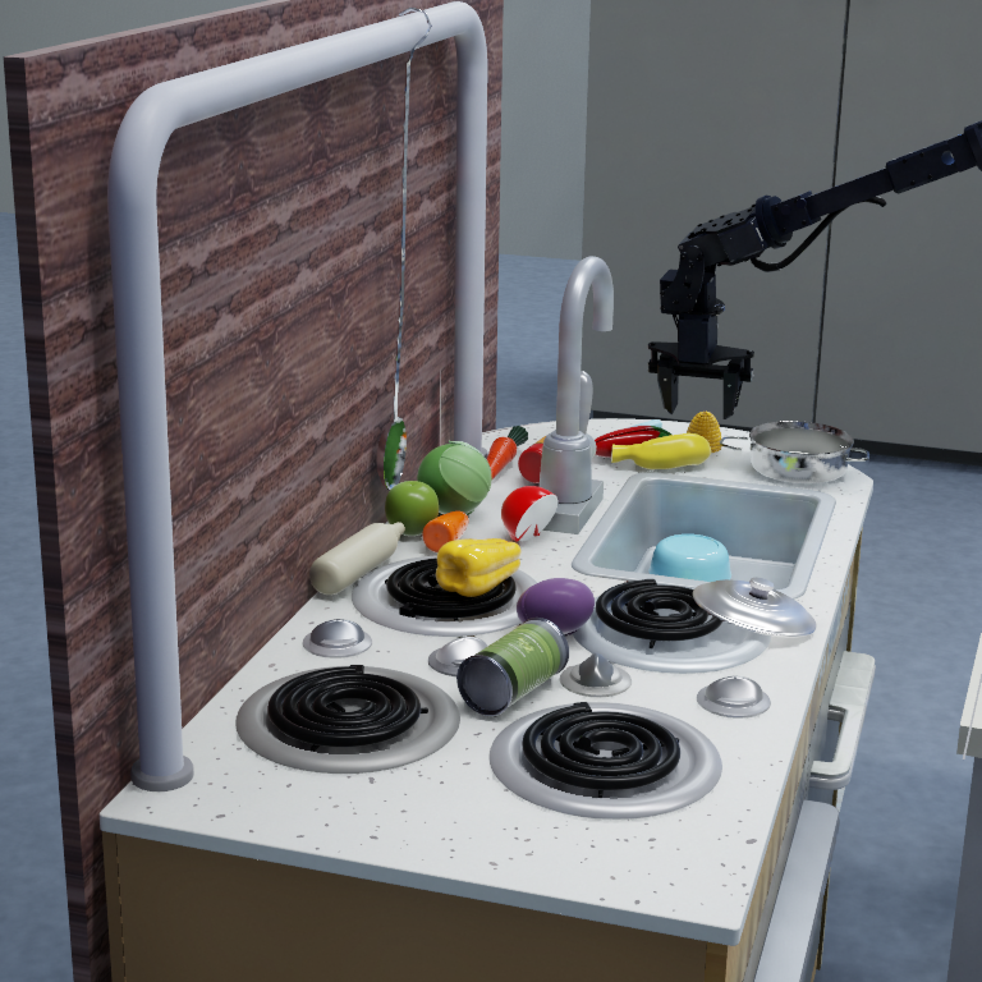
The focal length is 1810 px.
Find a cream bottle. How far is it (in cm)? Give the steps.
Pixel: (336, 570)
Edges: (347, 539), (369, 572)
Apparent size = sqrt((369 - 347)**2 + (572 - 539)**2) = 40 px
True size ~ 3.1 cm
Distance from the camera = focal length * true size / apparent size = 1810 * 3.1 / 40 = 140.3 cm
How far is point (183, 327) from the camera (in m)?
1.164
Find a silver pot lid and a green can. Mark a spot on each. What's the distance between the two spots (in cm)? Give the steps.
Silver pot lid: at (757, 610), depth ~ 136.6 cm
Green can: at (526, 668), depth ~ 124.7 cm
Offset in the image plane ~ 18.0 cm
Depth offset = 136.6 - 124.7 = 11.9 cm
Straight-line distance = sqrt(offset in the image plane**2 + depth offset**2) = sqrt(18.0**2 + 11.9**2) = 21.6 cm
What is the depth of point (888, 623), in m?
2.640
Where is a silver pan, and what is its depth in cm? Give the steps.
Pixel: (787, 453)
Edges: (751, 452), (868, 452)
Apparent size = 868 - 751 = 117 px
True size ~ 11.2 cm
Distance from the camera = focal length * true size / apparent size = 1810 * 11.2 / 117 = 173.3 cm
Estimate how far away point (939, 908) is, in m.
1.945
